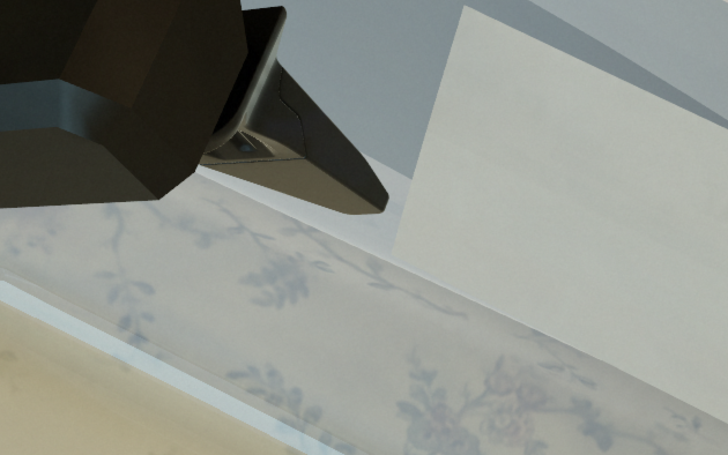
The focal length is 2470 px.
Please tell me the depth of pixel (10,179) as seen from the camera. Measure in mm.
433 millimeters
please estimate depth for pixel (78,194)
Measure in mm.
429 millimeters
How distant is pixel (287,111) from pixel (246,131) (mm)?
12 millimeters
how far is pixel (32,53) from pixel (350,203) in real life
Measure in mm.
101 millimeters
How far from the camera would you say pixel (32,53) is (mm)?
416 millimeters
